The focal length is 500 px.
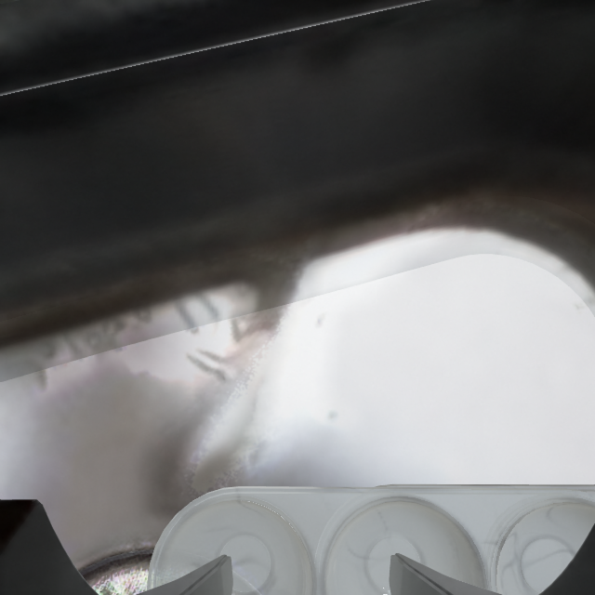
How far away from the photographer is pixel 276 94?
4.71 inches

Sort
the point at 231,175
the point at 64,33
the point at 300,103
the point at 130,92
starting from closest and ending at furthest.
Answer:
the point at 64,33, the point at 130,92, the point at 300,103, the point at 231,175

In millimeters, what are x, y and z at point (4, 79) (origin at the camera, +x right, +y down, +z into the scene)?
(-51, -38, 86)

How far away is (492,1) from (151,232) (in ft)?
0.38

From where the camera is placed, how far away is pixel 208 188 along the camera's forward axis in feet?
0.49

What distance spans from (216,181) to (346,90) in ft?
0.15

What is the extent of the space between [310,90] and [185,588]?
4.53 inches

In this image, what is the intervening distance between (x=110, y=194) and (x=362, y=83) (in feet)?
0.24

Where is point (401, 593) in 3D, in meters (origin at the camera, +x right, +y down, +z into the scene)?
(0.027, 0.077, 0.130)

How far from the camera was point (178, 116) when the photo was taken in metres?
0.12

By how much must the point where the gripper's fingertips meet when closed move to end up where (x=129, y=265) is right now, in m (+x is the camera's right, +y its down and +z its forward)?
(-0.063, -0.091, 0.029)

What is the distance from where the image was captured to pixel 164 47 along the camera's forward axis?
0.294 ft

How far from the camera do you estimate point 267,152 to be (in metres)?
0.14

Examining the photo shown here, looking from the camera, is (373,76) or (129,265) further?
(129,265)

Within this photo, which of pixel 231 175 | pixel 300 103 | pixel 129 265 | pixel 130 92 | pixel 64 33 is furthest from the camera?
pixel 129 265

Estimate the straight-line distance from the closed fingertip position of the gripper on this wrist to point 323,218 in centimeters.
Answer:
11.5

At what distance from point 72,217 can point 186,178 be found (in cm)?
3.5

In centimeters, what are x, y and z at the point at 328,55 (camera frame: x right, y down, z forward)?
(0.7, -5.5, 11.2)

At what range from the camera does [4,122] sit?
103 millimetres

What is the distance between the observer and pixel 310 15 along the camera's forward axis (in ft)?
0.30

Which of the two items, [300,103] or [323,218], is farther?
[323,218]

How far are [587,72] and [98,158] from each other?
14.1 cm

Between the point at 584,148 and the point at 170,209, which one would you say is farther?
the point at 584,148

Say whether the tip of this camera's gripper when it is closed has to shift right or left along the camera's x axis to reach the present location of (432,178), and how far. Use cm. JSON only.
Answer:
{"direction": "right", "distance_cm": 4.6}

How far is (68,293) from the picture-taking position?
176 millimetres

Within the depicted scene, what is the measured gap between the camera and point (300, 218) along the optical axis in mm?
180

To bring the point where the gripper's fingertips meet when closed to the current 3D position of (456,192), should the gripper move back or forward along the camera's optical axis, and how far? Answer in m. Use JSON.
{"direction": "forward", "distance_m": 0.043}
